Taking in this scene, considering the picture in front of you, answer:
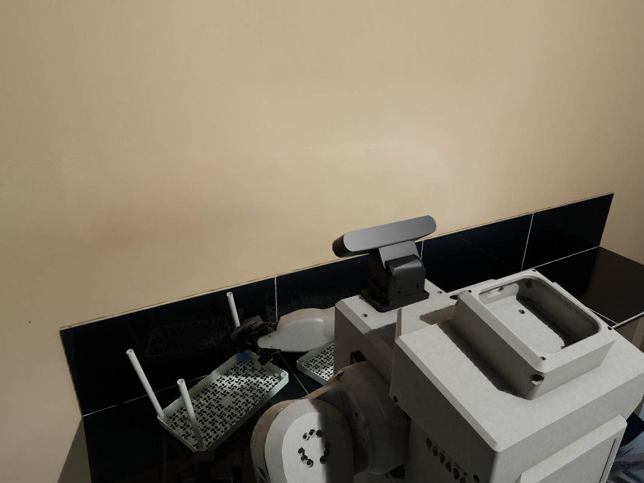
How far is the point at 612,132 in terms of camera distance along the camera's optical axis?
2.130 metres

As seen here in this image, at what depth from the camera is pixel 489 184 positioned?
1.861 meters

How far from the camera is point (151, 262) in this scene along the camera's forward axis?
1327 mm

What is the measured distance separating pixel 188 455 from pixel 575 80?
1.922 metres

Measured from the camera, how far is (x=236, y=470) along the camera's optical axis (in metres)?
1.041

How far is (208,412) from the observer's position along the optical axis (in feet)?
4.530

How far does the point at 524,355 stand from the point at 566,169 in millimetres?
1881

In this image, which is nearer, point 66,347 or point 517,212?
point 66,347

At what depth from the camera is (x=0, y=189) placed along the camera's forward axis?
109.5cm

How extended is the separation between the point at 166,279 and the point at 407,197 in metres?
0.845

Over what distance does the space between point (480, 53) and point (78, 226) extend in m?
1.339

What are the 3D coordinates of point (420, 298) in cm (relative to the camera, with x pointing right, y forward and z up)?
(15.7, 75.9, -9.2)

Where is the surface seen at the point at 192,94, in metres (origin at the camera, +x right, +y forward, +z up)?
(-0.323, 1.207, 0.367)

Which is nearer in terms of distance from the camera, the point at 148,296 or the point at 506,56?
the point at 148,296

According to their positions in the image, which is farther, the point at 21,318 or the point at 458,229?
the point at 458,229

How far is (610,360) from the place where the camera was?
532 millimetres

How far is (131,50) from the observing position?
43.62 inches
